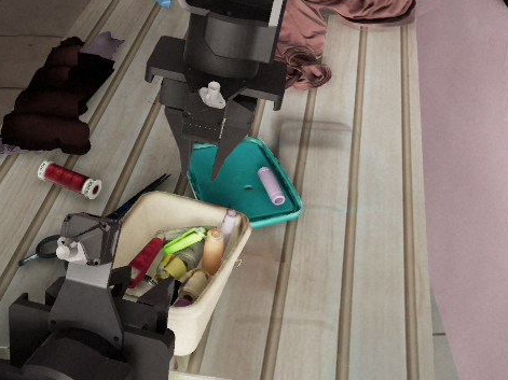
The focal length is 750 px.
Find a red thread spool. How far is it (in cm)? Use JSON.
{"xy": [81, 183], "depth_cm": 70.0}
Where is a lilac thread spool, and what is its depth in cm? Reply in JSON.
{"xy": [268, 179], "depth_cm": 72.7}
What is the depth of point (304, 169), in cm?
78.4
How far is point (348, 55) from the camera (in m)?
0.981
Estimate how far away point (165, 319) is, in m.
0.470
